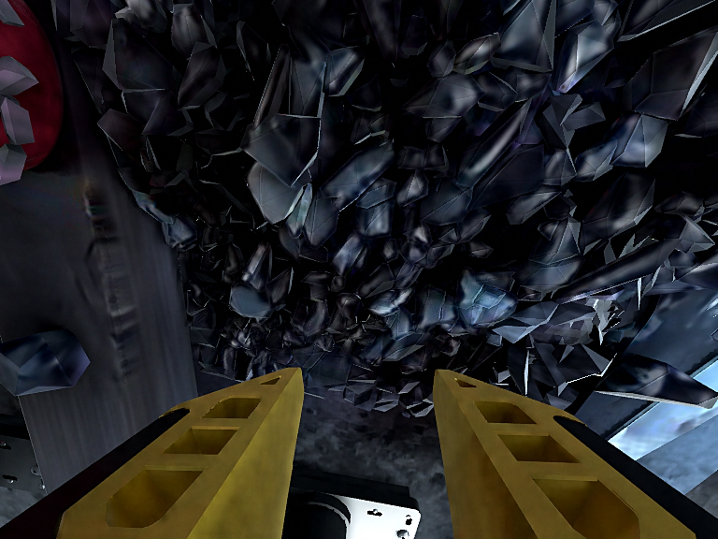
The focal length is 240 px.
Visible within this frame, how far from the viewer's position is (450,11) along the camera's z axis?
85 mm

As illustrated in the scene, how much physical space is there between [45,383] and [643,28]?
0.333 meters

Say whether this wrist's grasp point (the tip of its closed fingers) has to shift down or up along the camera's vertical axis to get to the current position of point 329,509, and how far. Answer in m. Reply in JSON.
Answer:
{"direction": "down", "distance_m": 0.186}

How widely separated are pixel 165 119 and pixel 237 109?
3.4 cm

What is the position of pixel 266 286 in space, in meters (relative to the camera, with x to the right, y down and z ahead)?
(-0.068, 0.013, 0.180)

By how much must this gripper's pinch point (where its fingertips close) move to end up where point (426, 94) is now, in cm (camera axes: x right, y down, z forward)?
(2.5, -11.0, 1.2)

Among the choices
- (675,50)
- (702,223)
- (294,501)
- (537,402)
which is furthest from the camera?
(294,501)

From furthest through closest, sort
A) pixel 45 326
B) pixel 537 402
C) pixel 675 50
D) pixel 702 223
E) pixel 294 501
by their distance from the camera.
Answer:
pixel 294 501, pixel 45 326, pixel 702 223, pixel 675 50, pixel 537 402

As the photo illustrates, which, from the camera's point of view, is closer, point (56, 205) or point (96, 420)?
point (56, 205)

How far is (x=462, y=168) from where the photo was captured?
0.374 feet

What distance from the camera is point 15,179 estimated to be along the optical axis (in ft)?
0.385

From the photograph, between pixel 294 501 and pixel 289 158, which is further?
pixel 294 501

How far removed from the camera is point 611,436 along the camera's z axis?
0.219 m

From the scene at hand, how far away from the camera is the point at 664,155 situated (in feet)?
0.384

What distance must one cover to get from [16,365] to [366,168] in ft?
0.720

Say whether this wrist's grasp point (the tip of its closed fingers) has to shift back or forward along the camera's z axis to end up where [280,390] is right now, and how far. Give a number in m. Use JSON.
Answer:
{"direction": "back", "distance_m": 0.020}

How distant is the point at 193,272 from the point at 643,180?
0.949 ft

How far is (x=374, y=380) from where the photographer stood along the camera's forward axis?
8.75 inches

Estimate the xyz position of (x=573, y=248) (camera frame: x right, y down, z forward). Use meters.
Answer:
(0.118, -0.012, 0.134)

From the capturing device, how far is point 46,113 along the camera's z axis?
0.120 meters

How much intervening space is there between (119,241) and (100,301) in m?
0.039

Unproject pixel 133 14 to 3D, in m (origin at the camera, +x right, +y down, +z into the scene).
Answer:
(-0.103, -0.116, 0.111)

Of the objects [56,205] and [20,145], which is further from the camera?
[56,205]

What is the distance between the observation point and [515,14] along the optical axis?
91mm

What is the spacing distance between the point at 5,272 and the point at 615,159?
0.343m

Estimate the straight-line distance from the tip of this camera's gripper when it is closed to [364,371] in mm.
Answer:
143

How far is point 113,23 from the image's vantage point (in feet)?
0.358
